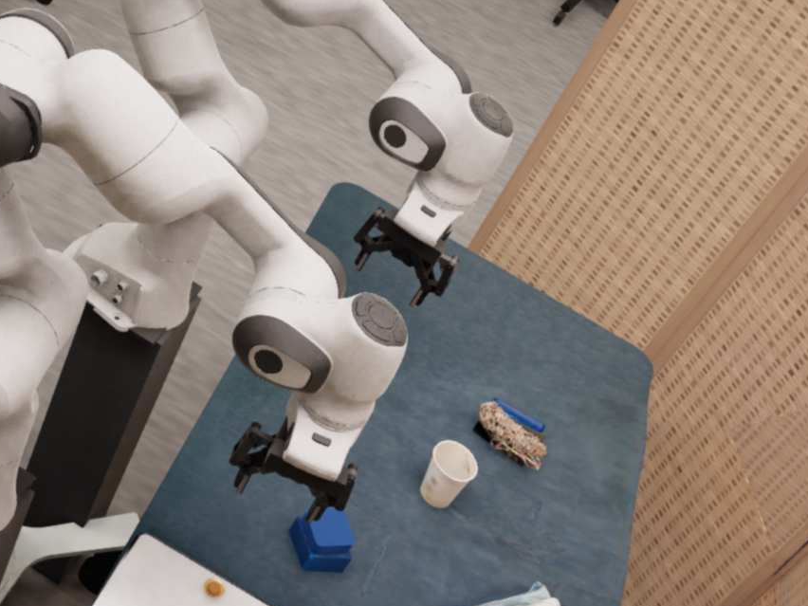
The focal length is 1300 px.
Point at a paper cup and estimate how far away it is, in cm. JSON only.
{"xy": [460, 469], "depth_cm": 201.1}
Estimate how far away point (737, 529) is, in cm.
250.7
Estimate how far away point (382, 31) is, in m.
1.749
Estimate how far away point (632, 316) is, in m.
2.747
